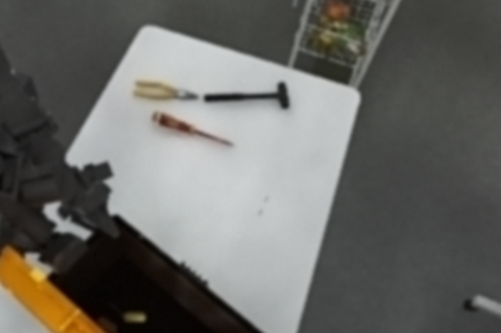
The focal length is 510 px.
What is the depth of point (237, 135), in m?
1.204
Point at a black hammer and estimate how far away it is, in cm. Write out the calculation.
Position in the image: (283, 98)
Endpoints: (203, 95), (287, 95)
Apparent size = 287 − 203 = 84 px
Actual size ≈ 20.5 cm
Distance from the camera = focal length × actual size / apparent size = 510 × 20.5 / 84 = 124.5 cm
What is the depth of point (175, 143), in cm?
118.2
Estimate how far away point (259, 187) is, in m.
1.140
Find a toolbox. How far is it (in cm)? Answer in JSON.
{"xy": [184, 325], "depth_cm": 98.0}
